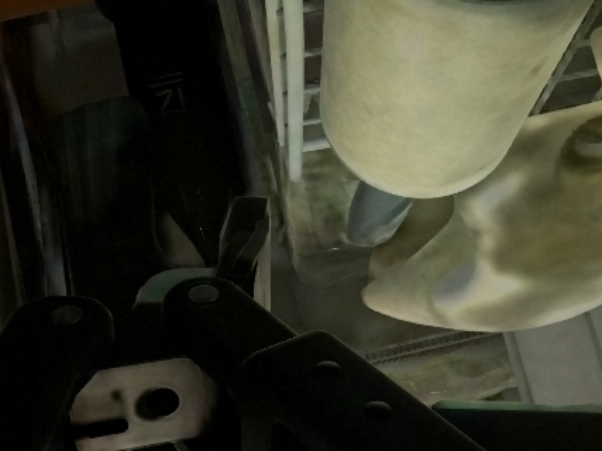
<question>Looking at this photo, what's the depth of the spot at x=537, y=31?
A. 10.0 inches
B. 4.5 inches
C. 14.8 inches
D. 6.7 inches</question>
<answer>D.</answer>
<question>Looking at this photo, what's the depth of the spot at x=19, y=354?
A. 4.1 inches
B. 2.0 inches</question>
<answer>A.</answer>
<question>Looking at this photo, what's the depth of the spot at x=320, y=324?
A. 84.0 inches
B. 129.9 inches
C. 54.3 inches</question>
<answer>A.</answer>
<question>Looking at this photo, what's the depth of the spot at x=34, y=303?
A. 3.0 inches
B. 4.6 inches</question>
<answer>B.</answer>
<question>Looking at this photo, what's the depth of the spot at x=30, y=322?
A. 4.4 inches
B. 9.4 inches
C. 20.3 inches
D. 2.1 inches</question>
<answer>A.</answer>
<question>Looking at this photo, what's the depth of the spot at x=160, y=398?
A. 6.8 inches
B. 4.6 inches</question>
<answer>B.</answer>
